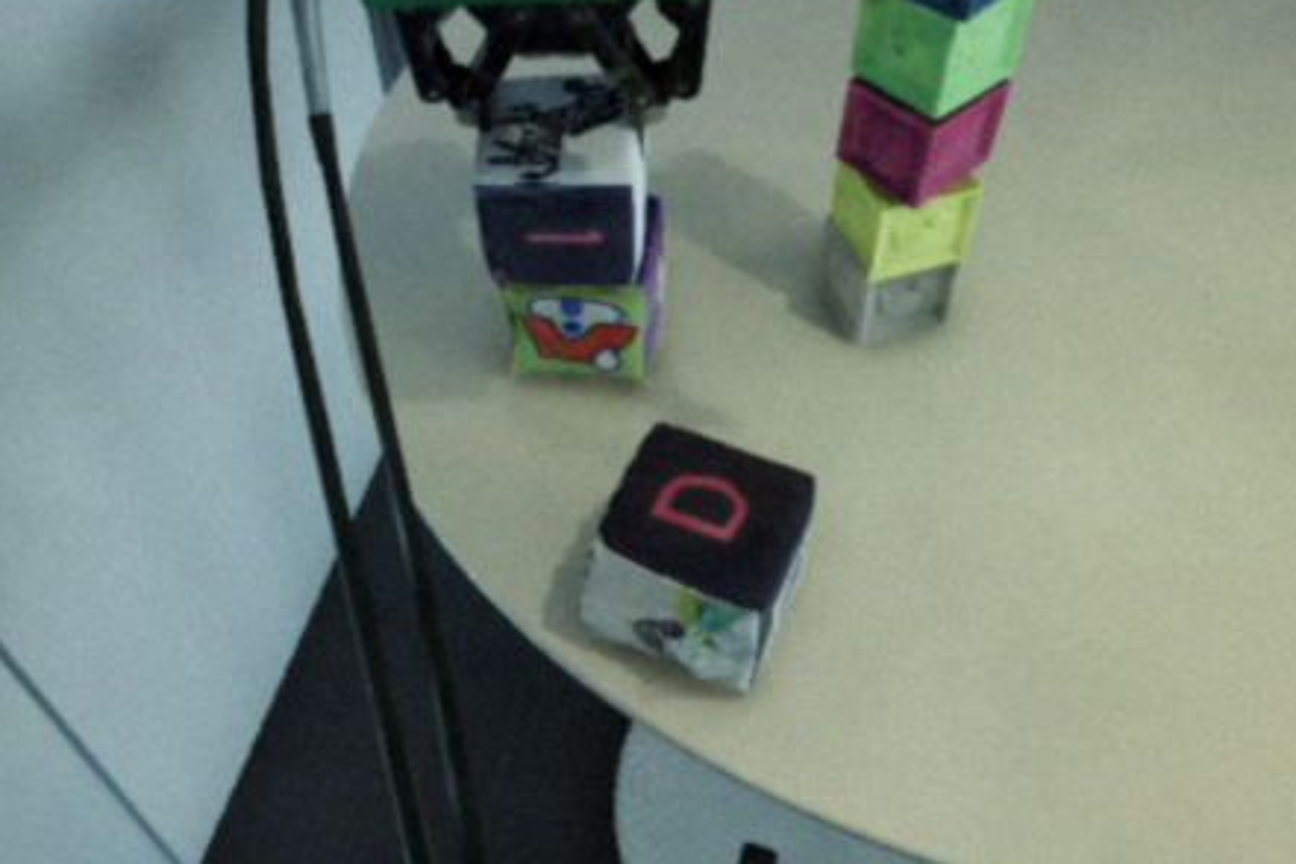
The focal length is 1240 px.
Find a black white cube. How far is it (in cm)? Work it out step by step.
Pixel: (677, 504)
Opposite edges: (657, 655), (740, 447)
Size in the image = sqrt((740 - 657)^2 + (655 - 447)^2) = 224 px
True size: about 10.2 cm
Distance from the camera = focal length * true size / size in the image = 1240 * 10.2 / 224 = 56.5 cm
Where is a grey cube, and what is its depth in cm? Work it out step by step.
Pixel: (909, 304)
Opposite edges: (820, 272), (945, 317)
Size in the image = sqrt((945 - 820)^2 + (317 - 272)^2) = 133 px
True size: about 7.5 cm
Distance from the camera = focal length * true size / size in the image = 1240 * 7.5 / 133 = 69.9 cm
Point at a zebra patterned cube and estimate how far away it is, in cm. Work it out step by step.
Pixel: (565, 221)
Opposite edges: (559, 77), (559, 284)
Size in the image = 284 - 77 = 207 px
True size: about 10.4 cm
Distance from the camera = focal length * true size / size in the image = 1240 * 10.4 / 207 = 62.3 cm
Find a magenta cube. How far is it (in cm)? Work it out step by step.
Pixel: (891, 124)
Opposite edges: (837, 141), (992, 144)
Size in the image = sqrt((992 - 837)^2 + (144 - 141)^2) = 155 px
True size: about 7.7 cm
Distance from the camera = focal length * true size / size in the image = 1240 * 7.7 / 155 = 61.6 cm
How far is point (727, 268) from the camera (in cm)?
76.1
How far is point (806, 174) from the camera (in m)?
0.81
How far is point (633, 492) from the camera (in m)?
0.56
